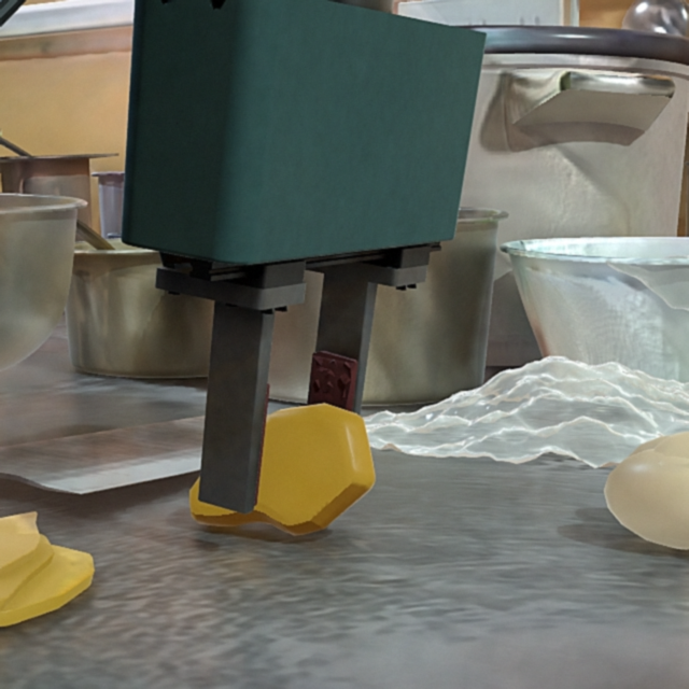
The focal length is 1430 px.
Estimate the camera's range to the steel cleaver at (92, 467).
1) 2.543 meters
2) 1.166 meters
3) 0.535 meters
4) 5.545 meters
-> 3)
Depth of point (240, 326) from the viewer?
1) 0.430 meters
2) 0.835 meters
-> 1)
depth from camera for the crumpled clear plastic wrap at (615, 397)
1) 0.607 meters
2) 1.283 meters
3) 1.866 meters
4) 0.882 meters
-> 1)
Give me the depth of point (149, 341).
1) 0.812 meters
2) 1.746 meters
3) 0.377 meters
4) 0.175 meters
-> 1)
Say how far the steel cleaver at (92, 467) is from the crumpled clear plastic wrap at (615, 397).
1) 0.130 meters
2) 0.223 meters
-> 2)
